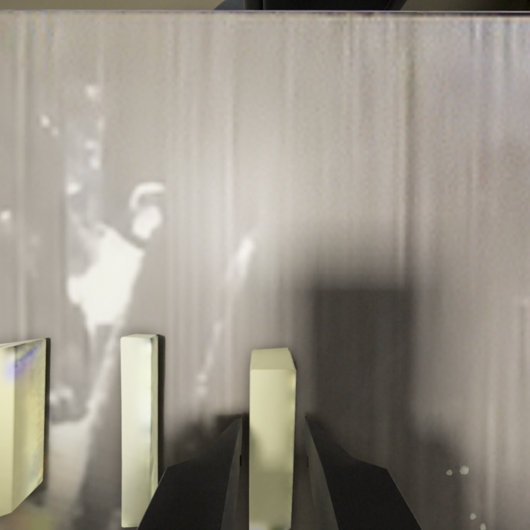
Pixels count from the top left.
Operator: move needed by the fingertips to reach the spot at (290, 1), gripper frame
Robot: 2.9 cm to the right / 36.0 cm up / 26.7 cm forward
